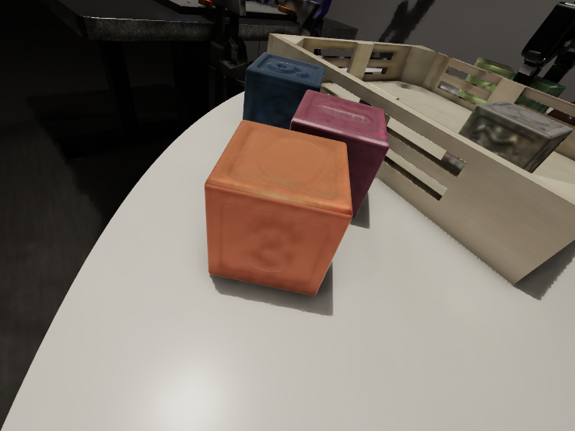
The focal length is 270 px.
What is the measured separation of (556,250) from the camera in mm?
137

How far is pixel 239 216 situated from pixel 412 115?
0.145 m

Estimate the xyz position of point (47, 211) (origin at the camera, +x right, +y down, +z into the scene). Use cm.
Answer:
(-89.8, -1.3, 101.7)

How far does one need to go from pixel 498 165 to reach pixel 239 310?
156 millimetres

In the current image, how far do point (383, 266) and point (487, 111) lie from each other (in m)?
0.154

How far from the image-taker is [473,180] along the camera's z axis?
0.160 metres

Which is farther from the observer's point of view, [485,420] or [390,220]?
[390,220]

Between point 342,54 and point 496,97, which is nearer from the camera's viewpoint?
point 496,97

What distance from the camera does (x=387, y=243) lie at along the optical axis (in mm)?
165

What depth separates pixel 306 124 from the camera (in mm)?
142

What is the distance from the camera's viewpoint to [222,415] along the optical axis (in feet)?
0.296

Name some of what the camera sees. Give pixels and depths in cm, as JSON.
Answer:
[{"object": "orange block", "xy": [266, 194], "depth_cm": 9.2}]

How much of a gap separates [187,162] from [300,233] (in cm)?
12.1

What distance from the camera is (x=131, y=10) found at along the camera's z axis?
38.2 cm

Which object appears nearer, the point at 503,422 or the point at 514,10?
the point at 503,422

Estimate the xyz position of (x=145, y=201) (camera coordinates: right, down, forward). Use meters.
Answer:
(-0.081, -0.008, 0.154)

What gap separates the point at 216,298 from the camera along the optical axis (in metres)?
0.120

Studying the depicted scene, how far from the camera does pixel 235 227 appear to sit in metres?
0.104
